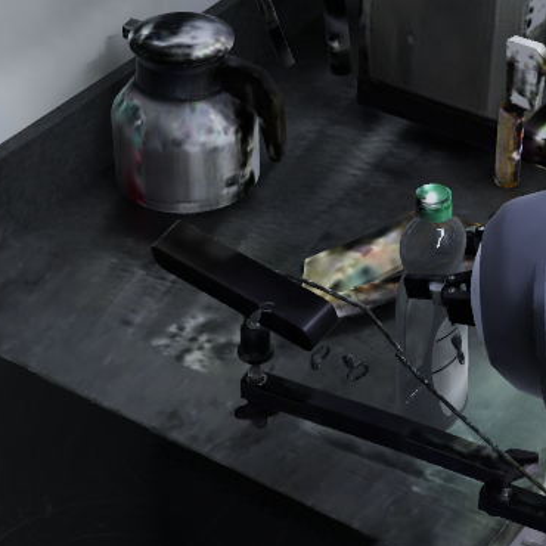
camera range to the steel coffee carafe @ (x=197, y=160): 1.72m.
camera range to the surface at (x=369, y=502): 1.41m.
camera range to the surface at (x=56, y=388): 1.53m.
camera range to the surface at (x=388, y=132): 1.89m.
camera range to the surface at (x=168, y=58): 1.68m.
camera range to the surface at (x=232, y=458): 1.46m.
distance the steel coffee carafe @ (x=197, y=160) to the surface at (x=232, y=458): 0.39m.
